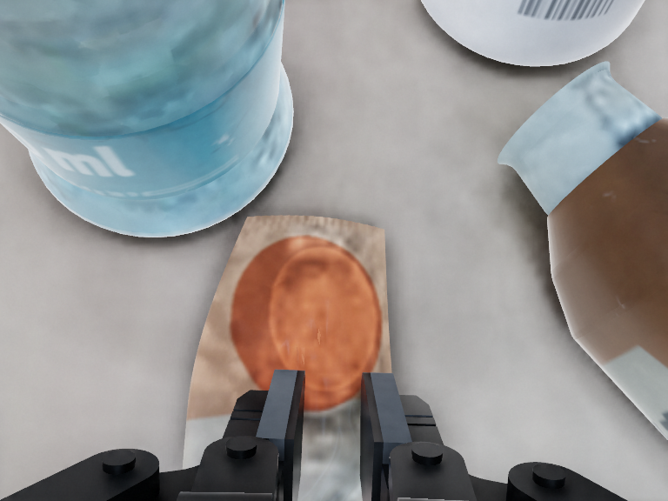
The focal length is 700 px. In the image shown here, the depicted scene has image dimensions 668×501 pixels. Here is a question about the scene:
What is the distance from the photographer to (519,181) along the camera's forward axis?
7.47 inches

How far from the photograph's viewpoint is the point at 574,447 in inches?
6.60

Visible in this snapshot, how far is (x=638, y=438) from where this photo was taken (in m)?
0.169

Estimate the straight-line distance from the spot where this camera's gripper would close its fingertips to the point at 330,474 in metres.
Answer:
0.011

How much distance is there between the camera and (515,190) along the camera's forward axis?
0.189m

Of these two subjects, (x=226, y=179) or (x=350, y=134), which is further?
(x=350, y=134)

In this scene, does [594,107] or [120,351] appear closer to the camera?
[594,107]

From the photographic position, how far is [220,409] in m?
0.159

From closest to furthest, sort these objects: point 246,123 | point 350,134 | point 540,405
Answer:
point 246,123, point 540,405, point 350,134

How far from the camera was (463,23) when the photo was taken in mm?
188

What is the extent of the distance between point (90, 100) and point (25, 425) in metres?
0.088

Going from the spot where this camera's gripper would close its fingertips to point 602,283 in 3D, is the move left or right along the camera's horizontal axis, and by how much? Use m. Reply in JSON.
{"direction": "right", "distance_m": 0.055}

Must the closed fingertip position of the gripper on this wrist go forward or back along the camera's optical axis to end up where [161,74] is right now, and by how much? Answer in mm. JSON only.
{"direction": "back", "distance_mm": 37}

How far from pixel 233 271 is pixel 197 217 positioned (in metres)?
0.016

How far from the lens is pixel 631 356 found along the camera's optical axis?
0.149 metres

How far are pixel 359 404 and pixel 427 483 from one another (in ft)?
0.172

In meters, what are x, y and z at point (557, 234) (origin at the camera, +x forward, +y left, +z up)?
(0.157, -0.050, 0.004)

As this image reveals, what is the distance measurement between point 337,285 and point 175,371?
44 mm

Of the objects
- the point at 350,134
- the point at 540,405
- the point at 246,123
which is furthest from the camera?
the point at 350,134

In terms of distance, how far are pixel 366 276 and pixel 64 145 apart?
75 millimetres

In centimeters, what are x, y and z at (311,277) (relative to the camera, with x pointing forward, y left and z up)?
(16.9, 0.5, -0.6)

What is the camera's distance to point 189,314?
0.175 metres

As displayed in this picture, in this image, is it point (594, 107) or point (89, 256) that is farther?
point (89, 256)

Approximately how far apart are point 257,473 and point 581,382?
0.321 feet

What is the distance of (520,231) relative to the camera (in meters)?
0.185

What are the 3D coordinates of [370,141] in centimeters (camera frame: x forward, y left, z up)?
(19.2, -1.0, 3.0)

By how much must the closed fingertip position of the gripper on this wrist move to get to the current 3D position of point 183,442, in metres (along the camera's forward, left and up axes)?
(0.013, 0.035, -0.007)
